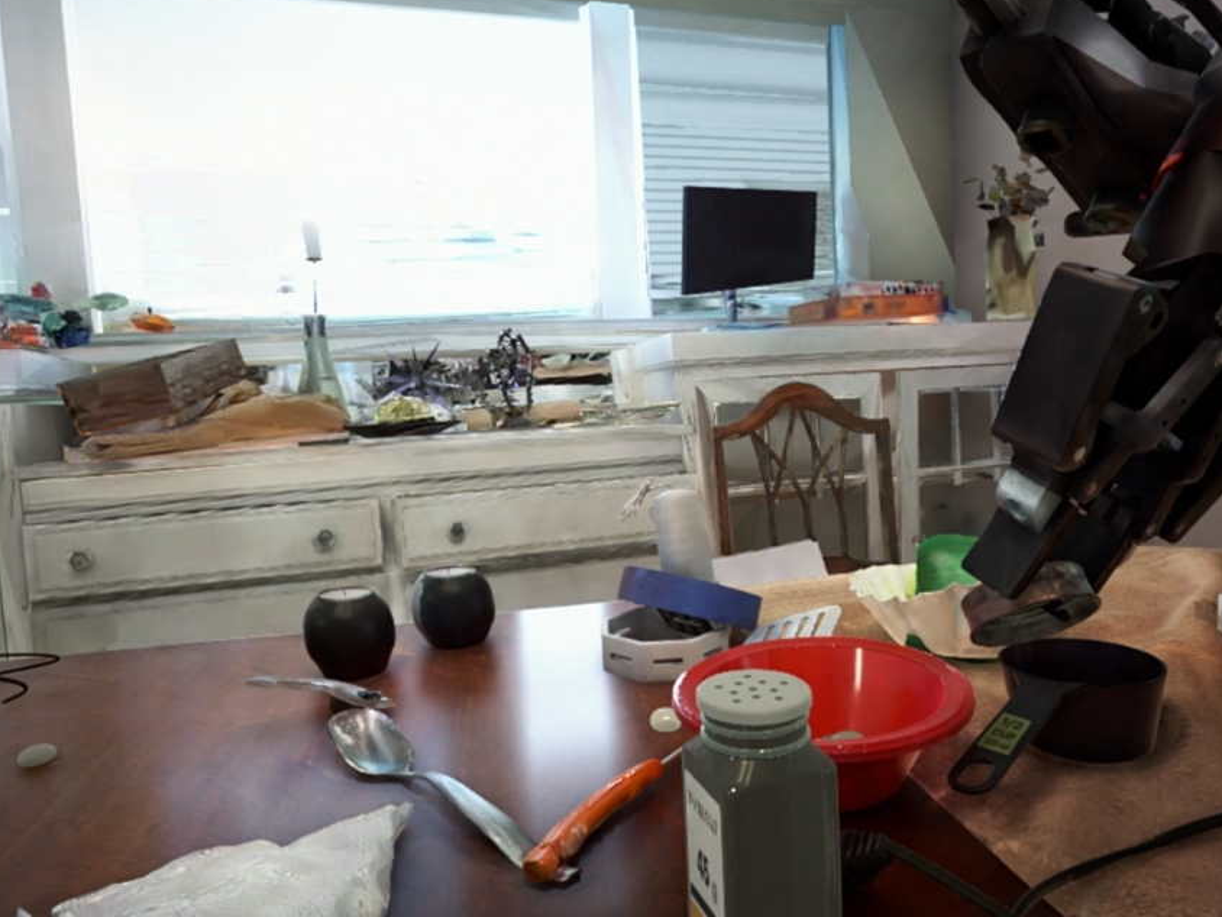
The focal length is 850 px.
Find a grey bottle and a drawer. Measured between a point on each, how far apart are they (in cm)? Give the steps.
Grey bottle: at (733, 769), depth ≈ 27.2 cm
Drawer: at (325, 532), depth ≈ 170.5 cm
Difference in the image plane ≈ 65.6 cm
Depth difference = 170.5 − 27.2 = 143.3 cm
Total distance = √(difference in the image plane² + depth difference²) = √(65.6² + 143.3²) = 157.6 cm
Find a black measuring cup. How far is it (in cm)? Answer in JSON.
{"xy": [1080, 687], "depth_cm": 41.3}
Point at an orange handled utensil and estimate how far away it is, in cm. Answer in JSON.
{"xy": [597, 804], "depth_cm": 38.8}
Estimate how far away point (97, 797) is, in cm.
45.7
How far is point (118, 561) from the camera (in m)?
1.624
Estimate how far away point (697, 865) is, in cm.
29.3
